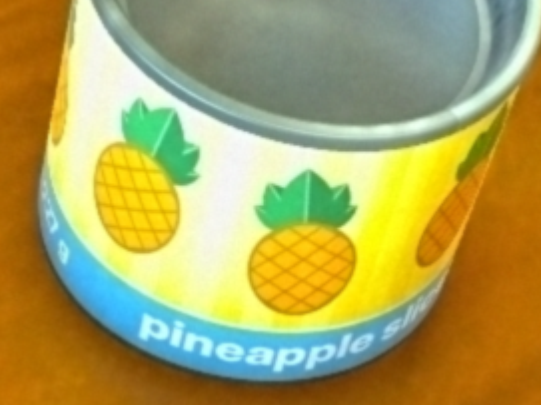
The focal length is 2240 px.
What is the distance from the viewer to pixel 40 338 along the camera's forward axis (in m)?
0.33

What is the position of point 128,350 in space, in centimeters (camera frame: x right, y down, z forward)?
(-2.1, 2.2, 32.9)

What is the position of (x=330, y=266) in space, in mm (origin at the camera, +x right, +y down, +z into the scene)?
(8, 9, 308)

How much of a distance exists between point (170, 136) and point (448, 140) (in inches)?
1.44

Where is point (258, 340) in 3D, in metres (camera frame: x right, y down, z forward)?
(-0.002, 0.020, 0.319)

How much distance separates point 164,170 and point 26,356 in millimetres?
43

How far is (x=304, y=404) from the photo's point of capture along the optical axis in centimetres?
32.8

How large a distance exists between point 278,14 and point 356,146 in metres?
0.03

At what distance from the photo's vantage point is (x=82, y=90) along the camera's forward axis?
0.31 m

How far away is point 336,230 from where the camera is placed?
30.2cm

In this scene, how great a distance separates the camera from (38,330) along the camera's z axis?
0.33 meters

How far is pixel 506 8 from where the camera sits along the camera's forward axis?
0.31 metres

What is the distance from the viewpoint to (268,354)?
32.2 centimetres

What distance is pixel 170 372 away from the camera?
1.075ft

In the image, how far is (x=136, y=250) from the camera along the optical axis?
31.3 centimetres
